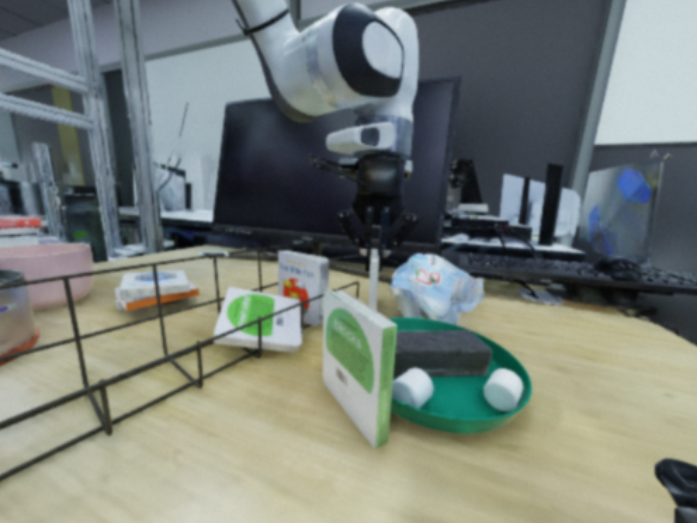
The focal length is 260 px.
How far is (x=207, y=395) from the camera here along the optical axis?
0.248 metres

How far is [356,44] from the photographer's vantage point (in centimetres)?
27.4

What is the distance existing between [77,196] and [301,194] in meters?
0.624

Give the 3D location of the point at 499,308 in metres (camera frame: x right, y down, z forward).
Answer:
(0.283, 0.089, 0.500)

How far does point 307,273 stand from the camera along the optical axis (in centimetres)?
37.7

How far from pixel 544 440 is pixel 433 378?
0.316 feet

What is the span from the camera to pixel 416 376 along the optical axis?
0.786 feet

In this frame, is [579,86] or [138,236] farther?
[579,86]

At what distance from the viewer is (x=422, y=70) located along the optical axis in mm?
1738

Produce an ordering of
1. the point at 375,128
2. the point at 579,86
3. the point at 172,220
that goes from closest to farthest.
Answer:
the point at 375,128, the point at 172,220, the point at 579,86

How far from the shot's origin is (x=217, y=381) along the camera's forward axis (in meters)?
0.267

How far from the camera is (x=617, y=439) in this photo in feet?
0.737

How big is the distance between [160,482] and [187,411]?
62 millimetres

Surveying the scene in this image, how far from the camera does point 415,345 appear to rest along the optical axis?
289mm

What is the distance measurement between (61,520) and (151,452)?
4.8cm

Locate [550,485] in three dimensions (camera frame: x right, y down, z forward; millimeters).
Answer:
(138, 154, 184)

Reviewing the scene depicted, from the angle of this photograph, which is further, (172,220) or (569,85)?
(569,85)
